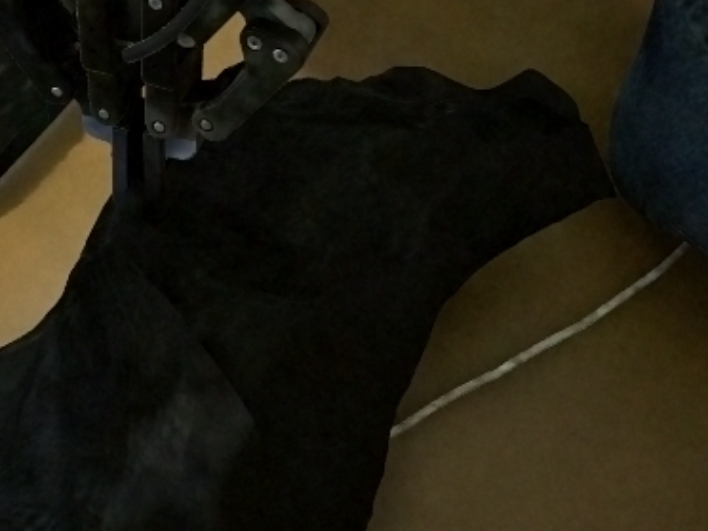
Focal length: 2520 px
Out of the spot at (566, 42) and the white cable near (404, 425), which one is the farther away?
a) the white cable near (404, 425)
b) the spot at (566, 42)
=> b
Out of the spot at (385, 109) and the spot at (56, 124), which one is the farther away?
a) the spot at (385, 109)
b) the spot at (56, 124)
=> b
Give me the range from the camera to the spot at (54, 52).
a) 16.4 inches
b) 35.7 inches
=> b
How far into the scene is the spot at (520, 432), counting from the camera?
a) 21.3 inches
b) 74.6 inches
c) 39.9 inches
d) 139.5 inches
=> c
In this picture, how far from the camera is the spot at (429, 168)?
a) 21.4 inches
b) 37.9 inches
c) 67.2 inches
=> b
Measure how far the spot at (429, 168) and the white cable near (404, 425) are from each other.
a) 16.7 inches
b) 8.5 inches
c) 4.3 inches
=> c
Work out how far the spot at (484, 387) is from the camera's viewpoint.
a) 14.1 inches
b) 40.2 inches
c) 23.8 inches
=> b
